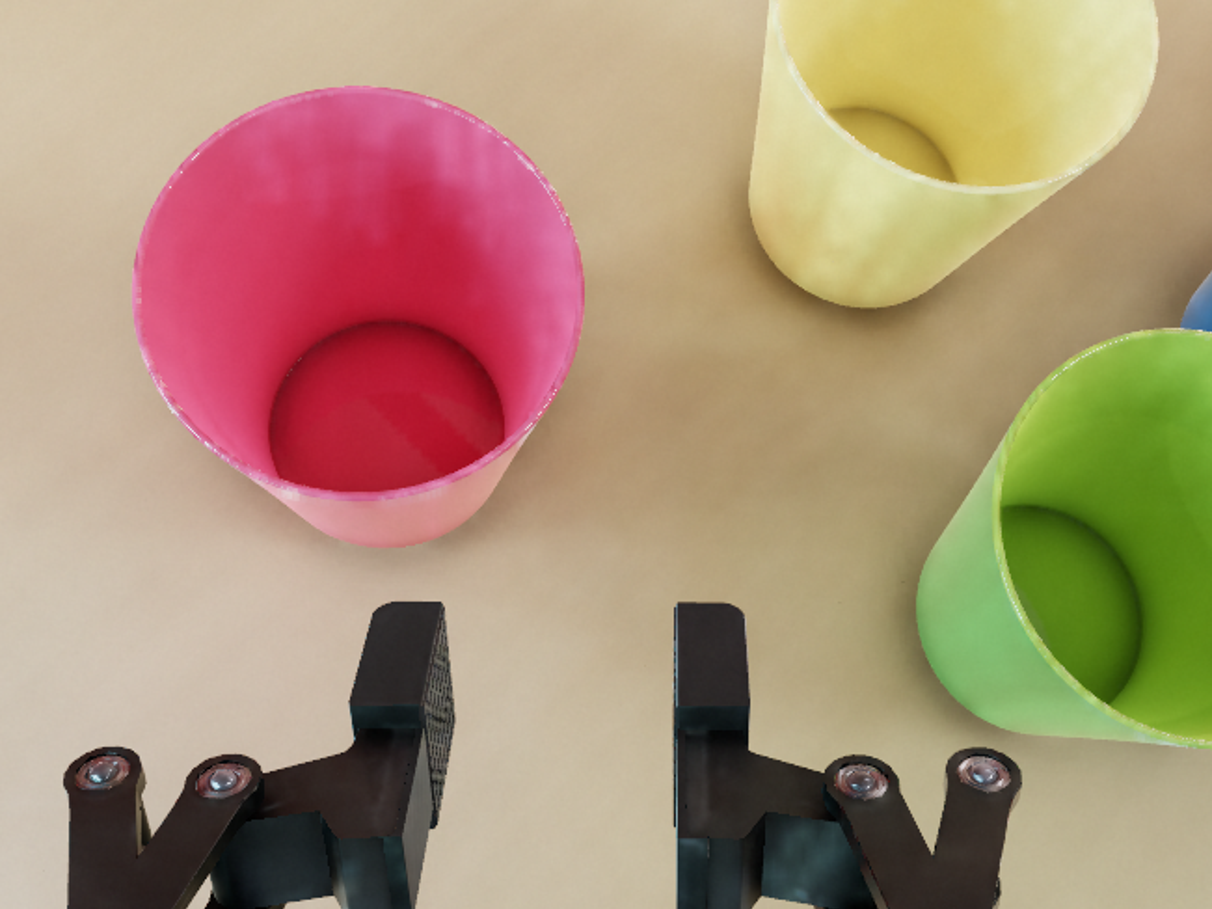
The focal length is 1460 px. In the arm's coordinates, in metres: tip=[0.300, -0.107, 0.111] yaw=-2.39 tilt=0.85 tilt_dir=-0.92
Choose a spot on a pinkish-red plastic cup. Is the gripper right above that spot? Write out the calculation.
Pinkish-red plastic cup: pixel (436, 341)
Spot straight below the gripper: (519, 775)
Gap right in the picture ≈ -0.022 m
Gap up in the picture ≈ 0.095 m
Picture right, in the arm's axes = (cos(yaw), sin(yaw)) = (cos(-2.39), sin(-2.39)) = (-0.731, -0.683)
Picture up, in the arm's axes = (-sin(yaw), cos(yaw)) = (0.683, -0.731)
Move = gap right × picture right + gap up × picture up = -0.022 × (-0.731, -0.683) + 0.095 × (0.683, -0.731) = (0.081, -0.054) m
Target = tip + move = (0.300, -0.107) + (0.081, -0.054) = (0.381, -0.161) m
Length of the move = √(0.081² + (-0.054)²) = 0.097 m
Lined up (within 0.02 m)? 0.097 ≥ 0.02, so no
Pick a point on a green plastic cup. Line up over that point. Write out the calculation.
Green plastic cup: pixel (1145, 613)
Spot straight below the gripper: (519, 775)
Gap right in the picture ≈ 0.140 m
Gap up in the picture ≈ 0.038 m
Picture right, in the arm's axes = (cos(yaw), sin(yaw)) = (cos(-2.39), sin(-2.39)) = (-0.731, -0.683)
Picture up, in the arm's axes = (-sin(yaw), cos(yaw)) = (0.683, -0.731)
Move = gap right × picture right + gap up × picture up = 0.140 × (-0.731, -0.683) + 0.038 × (0.683, -0.731) = (-0.076, -0.123) m
Target = tip + move = (0.300, -0.107) + (-0.076, -0.123) = (0.224, -0.230) m
Length of the move = √((-0.076)² + (-0.123)²) = 0.145 m
Lined up before the move (within 0.02 m)? 0.145 ≥ 0.02, so no
